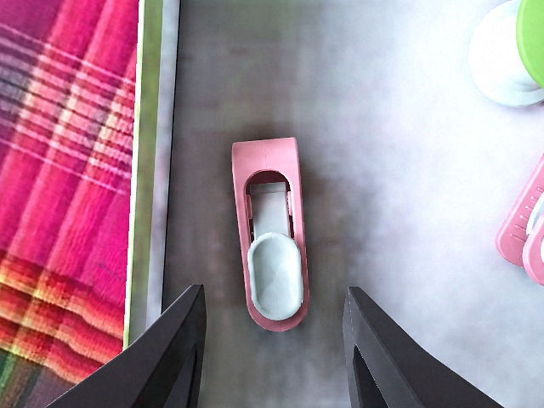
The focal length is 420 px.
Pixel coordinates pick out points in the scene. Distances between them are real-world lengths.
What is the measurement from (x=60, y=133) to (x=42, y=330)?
0.212 feet

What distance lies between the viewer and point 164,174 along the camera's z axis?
0.122 metres

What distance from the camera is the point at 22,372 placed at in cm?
14.0

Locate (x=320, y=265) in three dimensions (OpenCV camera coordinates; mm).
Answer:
(15, 20, 133)

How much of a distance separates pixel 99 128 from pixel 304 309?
8.3 cm

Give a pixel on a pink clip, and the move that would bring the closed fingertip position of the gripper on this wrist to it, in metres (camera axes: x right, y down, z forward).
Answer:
(277, 200), offset (0.001, -0.027, 0.003)

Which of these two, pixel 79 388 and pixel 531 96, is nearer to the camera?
pixel 79 388

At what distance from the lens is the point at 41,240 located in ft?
0.442

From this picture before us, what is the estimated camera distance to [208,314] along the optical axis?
13.5 centimetres

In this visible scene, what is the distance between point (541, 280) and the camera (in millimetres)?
114

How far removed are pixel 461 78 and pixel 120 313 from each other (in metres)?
0.130

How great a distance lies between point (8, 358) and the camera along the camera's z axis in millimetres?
139

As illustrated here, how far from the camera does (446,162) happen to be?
0.423ft

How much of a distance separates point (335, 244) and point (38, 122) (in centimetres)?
10.0

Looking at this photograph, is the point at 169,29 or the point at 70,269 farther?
the point at 70,269

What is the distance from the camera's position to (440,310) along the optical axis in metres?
0.134

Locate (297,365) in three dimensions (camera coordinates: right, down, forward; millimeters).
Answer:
(8, 53, 137)

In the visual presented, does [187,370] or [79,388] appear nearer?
[79,388]
